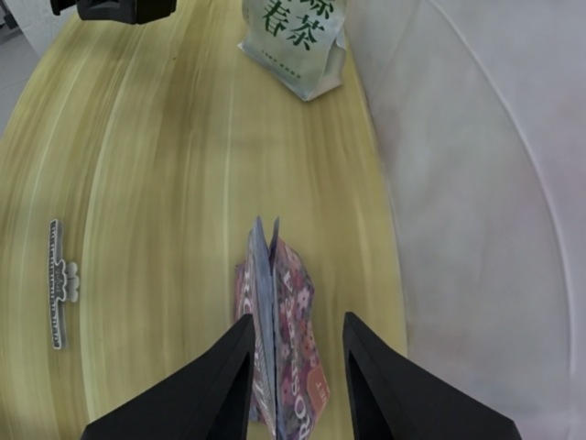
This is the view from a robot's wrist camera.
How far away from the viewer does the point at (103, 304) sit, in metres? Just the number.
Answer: 0.240
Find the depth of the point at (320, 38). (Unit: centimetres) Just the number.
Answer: 26.2
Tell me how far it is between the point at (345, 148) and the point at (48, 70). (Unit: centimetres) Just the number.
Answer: 54.8
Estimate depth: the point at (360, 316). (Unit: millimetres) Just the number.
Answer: 270
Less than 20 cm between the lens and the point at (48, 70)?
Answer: no
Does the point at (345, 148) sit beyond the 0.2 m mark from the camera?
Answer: yes
